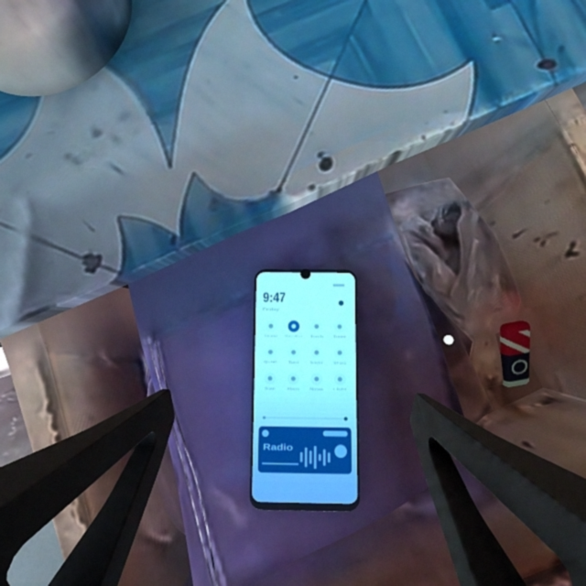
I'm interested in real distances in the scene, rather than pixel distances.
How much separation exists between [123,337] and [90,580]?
189 mm

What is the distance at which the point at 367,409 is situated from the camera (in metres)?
0.205

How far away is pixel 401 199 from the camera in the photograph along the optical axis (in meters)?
0.233

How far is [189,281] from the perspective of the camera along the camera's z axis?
8.48 inches

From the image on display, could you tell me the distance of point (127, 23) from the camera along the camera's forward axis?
0.449 ft

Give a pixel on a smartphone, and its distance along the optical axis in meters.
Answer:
[288, 461], 0.194 meters

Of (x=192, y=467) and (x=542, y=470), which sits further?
(x=192, y=467)

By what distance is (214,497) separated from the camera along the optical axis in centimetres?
19.6

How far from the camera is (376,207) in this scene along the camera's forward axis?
0.228 meters

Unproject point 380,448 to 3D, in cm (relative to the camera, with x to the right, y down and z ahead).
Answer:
(6.0, 10.7, 20.4)

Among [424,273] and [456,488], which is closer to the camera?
[456,488]

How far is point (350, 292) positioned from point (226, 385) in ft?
0.353

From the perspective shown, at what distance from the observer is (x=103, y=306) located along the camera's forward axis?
230mm

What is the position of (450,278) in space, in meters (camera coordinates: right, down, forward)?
(0.129, -0.012, 0.242)

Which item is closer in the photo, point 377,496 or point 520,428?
point 377,496

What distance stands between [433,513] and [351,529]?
0.053 m

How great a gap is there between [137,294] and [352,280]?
0.503 feet

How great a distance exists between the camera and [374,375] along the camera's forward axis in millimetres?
208

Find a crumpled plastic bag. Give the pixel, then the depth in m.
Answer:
[477,300], 0.247 m
